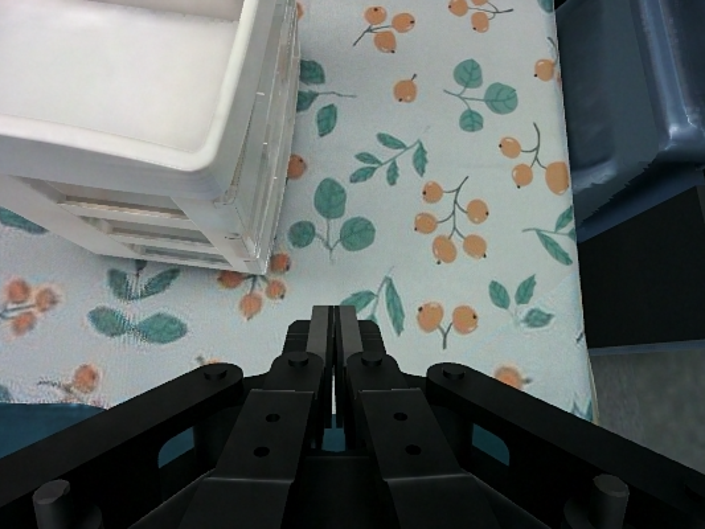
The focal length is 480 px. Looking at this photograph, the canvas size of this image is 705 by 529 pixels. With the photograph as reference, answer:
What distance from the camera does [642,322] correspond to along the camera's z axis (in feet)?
1.74

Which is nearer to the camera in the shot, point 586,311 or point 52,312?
point 52,312

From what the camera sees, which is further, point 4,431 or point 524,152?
point 524,152

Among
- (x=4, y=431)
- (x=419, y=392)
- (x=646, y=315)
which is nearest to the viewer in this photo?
(x=419, y=392)

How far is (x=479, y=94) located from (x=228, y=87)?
1.044ft

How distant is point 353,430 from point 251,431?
4.1cm

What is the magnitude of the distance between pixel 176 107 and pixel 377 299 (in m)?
0.23

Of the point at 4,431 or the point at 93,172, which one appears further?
the point at 4,431

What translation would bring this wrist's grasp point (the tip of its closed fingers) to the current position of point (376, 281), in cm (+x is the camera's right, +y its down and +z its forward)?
(2.6, -1.0, 25.6)

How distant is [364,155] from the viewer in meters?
0.43

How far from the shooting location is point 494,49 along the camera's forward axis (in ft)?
1.52

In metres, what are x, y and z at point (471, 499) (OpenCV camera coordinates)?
(0.015, 0.030, 0.062)

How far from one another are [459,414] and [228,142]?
0.502ft

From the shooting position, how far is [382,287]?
1.336 ft

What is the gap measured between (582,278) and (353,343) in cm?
60.7

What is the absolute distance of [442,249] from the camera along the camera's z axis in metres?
0.42

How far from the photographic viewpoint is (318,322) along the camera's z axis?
0.14 m

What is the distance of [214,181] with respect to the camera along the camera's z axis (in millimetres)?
205

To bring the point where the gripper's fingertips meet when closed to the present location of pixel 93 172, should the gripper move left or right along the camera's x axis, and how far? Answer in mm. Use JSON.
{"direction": "left", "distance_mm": 103}

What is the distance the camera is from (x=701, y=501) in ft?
0.23

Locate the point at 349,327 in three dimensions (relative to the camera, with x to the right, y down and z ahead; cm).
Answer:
(-0.1, 1.8, 13.5)

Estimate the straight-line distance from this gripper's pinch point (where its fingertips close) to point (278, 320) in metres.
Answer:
0.25

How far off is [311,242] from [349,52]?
19.1 centimetres

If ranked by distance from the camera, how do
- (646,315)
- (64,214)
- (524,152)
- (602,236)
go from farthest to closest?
(602,236)
(646,315)
(524,152)
(64,214)

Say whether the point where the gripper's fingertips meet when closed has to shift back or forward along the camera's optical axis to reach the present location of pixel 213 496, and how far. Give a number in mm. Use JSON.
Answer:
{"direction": "back", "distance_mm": 91}

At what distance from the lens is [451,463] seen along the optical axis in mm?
72

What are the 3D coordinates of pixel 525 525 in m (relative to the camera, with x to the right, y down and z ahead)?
(0.025, 0.037, 0.068)
